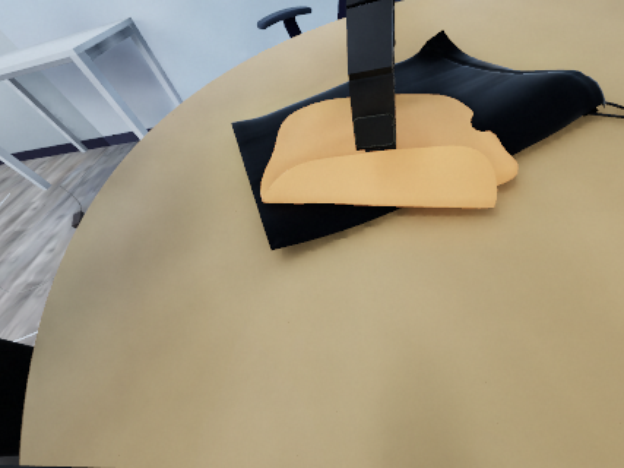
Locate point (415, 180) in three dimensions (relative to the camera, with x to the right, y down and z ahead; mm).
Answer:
(82, -42, 199)

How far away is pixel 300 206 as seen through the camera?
230mm

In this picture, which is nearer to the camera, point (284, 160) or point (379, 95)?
point (379, 95)

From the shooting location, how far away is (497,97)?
0.826ft

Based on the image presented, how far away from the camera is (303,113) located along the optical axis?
0.974ft

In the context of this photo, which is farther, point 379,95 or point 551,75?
point 551,75

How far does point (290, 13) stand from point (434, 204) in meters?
1.30

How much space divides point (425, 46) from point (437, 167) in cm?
29.2

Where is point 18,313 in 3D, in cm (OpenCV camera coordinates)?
(-144.4, 39.6, 130.3)

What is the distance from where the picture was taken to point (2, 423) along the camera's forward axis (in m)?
0.40

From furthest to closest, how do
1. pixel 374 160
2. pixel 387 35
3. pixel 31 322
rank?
pixel 31 322
pixel 374 160
pixel 387 35

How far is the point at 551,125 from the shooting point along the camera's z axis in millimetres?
221

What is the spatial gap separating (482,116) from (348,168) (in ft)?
0.48

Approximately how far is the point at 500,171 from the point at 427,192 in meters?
0.07

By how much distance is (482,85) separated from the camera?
0.919ft

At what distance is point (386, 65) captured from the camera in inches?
5.44

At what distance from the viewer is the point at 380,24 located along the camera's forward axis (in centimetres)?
13.6
